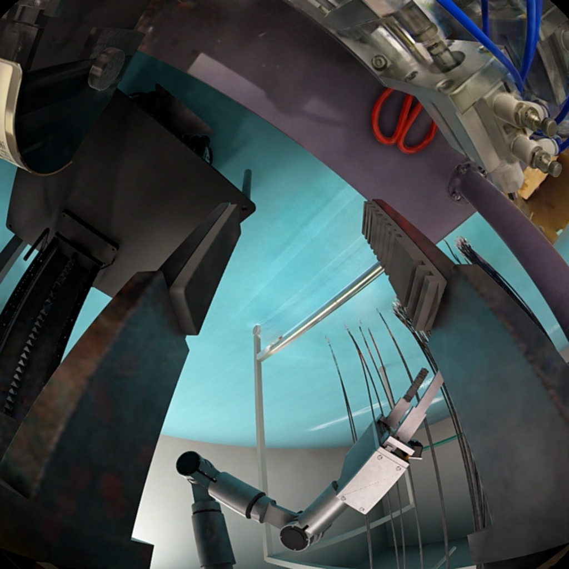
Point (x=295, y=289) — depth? Approximately 47.1 in.
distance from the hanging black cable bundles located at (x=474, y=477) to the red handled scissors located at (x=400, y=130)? Approximately 22.9 in.
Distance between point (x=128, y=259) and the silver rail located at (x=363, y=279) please Approximately 28.0 in.
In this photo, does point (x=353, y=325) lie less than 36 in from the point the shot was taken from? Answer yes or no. No.
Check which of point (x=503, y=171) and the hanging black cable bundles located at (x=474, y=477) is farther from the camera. The hanging black cable bundles located at (x=474, y=477).
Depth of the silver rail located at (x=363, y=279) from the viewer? Approximately 34.5 in.
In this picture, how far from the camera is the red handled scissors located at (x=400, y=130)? Approximately 8.5 in.
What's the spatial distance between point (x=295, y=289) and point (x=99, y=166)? Approximately 36.7 in.
